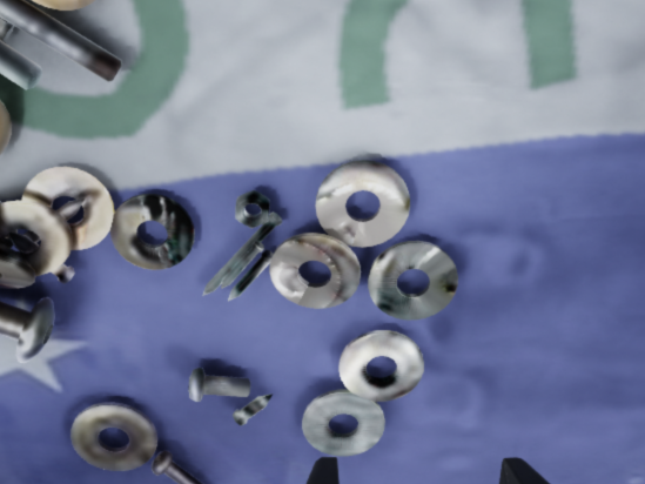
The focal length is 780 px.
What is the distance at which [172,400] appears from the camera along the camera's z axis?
15.9 centimetres

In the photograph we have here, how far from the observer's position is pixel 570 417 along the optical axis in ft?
0.532

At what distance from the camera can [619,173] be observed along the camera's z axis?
0.447ft

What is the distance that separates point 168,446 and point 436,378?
58 mm

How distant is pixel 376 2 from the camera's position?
0.122 meters

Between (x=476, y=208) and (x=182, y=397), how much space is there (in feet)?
0.229

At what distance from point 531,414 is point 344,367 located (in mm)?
41

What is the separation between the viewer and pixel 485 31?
124 millimetres

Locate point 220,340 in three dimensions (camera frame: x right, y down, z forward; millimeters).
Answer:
(-20, 19, 152)

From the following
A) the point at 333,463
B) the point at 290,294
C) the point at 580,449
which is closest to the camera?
the point at 333,463

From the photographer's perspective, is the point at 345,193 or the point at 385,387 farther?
the point at 385,387

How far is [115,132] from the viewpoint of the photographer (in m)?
0.131

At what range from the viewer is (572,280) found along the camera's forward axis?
0.147m

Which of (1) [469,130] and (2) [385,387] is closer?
(1) [469,130]

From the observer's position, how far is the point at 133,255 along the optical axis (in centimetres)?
14.0

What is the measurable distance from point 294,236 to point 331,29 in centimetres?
3.6

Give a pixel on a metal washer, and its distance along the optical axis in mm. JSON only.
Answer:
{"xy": [348, 360], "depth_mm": 152}

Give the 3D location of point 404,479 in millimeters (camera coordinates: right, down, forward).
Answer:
(18, 51, 170)
